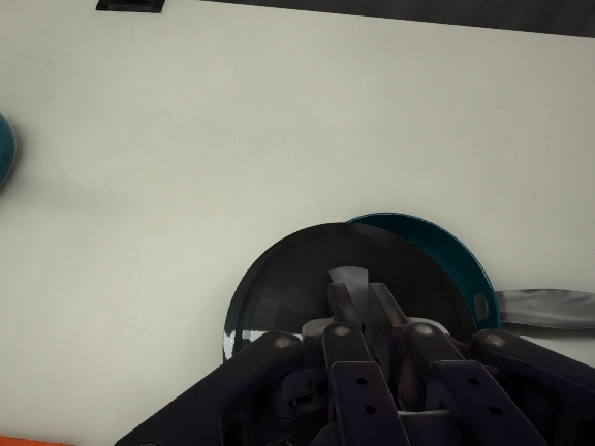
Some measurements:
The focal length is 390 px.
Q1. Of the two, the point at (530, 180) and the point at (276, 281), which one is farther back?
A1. the point at (530, 180)

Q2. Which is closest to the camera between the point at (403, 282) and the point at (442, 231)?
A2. The nearer one is the point at (403, 282).

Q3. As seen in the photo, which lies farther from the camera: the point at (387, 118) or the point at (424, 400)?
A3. The point at (387, 118), by depth.

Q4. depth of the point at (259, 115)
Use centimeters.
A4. Its depth is about 31.8 cm.

